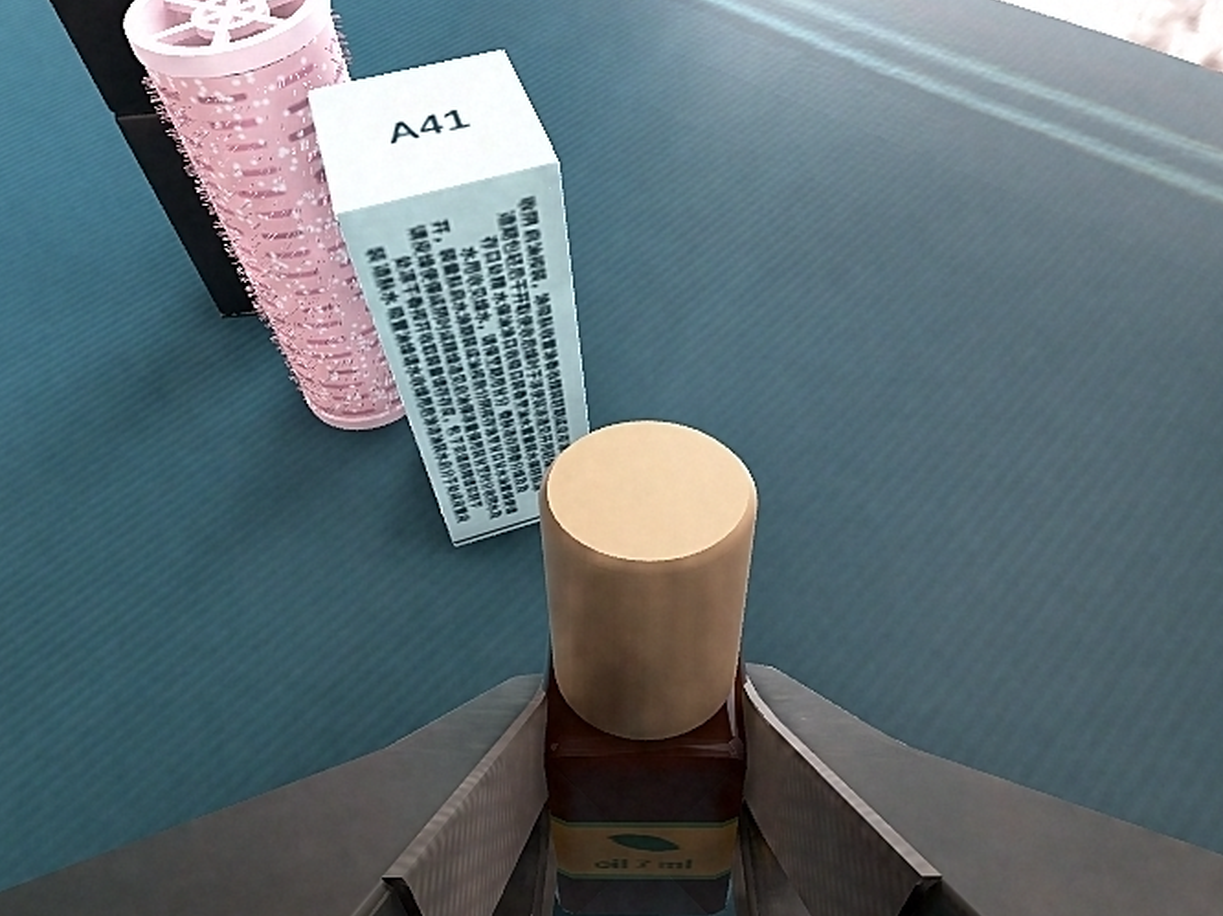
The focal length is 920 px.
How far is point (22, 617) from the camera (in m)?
0.140
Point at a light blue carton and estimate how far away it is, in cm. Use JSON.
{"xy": [428, 156], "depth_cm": 9.7}
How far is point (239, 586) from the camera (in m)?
0.142
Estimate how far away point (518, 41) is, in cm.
23.3
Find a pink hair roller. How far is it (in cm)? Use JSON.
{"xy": [252, 144], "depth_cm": 11.5}
